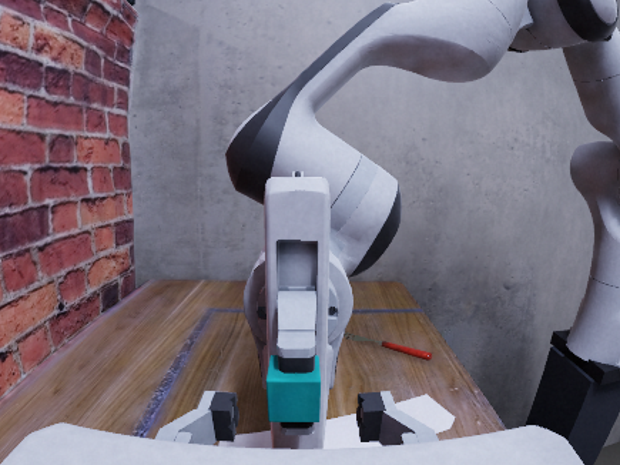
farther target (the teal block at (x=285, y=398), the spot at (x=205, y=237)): The spot at (x=205, y=237)
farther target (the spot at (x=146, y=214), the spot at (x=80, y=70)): The spot at (x=146, y=214)
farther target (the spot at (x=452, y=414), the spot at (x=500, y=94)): The spot at (x=500, y=94)
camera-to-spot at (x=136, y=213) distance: 99.2 centimeters
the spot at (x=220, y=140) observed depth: 96.2 centimeters
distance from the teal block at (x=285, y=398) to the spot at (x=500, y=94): 108.9 centimeters
